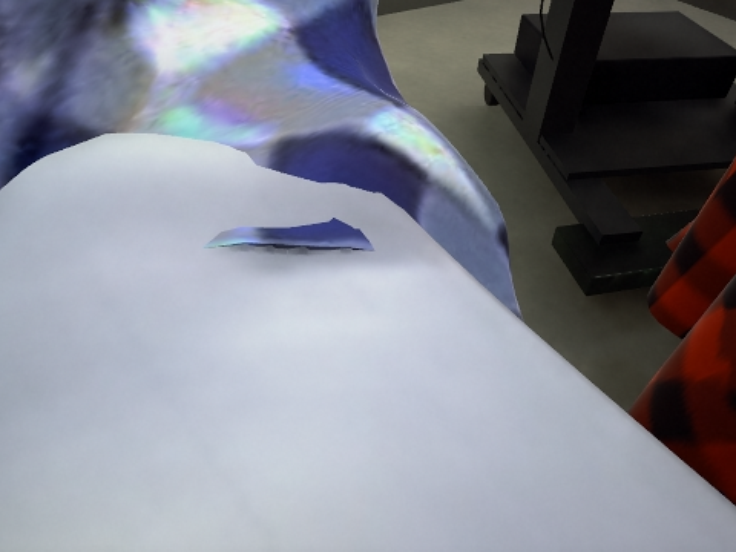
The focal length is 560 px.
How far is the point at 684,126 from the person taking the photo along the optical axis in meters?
1.079

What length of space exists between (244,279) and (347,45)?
0.335ft

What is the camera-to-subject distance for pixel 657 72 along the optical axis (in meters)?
1.100

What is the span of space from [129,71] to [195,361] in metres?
0.091

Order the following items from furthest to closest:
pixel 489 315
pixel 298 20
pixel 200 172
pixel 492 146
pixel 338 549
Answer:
1. pixel 492 146
2. pixel 298 20
3. pixel 200 172
4. pixel 489 315
5. pixel 338 549

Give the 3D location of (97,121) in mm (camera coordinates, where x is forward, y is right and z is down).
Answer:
(141, -66, -38)

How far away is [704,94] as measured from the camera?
1.154 metres

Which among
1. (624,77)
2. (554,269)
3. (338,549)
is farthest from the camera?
(624,77)

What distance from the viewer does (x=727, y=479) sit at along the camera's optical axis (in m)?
0.325

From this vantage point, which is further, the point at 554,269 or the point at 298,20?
the point at 554,269

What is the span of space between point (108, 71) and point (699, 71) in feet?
4.199

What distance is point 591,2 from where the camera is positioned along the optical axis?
2.873 ft

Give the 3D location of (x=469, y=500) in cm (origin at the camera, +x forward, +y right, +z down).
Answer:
(6.9, 1.3, 2.8)

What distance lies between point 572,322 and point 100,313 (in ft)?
2.800

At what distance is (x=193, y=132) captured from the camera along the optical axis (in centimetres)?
14.5

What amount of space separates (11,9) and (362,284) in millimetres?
112

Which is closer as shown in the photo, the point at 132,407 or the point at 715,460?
the point at 132,407

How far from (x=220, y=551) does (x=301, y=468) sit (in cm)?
1.3

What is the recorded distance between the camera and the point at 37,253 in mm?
112

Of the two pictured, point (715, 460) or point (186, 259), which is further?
point (715, 460)

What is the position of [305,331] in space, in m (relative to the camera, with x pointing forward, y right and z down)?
(0.094, -0.010, 0.009)

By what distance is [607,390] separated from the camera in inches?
30.39

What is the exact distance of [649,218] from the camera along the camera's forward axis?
3.019 feet
